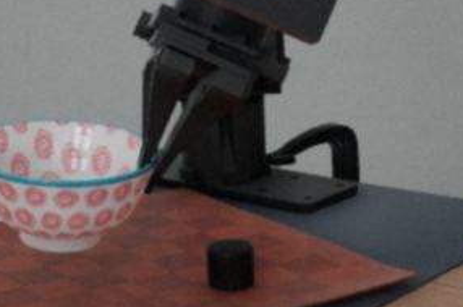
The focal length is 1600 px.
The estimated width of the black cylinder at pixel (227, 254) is 2.8 centimetres.
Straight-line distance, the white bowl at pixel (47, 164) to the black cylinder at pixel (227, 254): 14.0 centimetres.
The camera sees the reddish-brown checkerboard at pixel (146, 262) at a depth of 102.8 centimetres.
